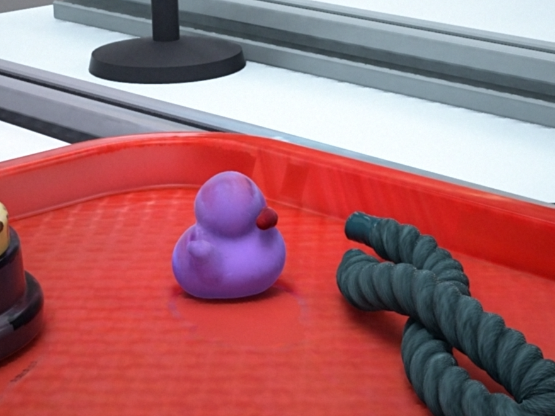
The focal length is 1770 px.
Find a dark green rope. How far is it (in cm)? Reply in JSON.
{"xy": [427, 337], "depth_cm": 43.9}
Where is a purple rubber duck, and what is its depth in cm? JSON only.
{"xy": [206, 257], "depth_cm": 49.1}
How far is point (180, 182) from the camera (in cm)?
61.3
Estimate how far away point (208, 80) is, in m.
0.86
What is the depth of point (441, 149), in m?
0.73
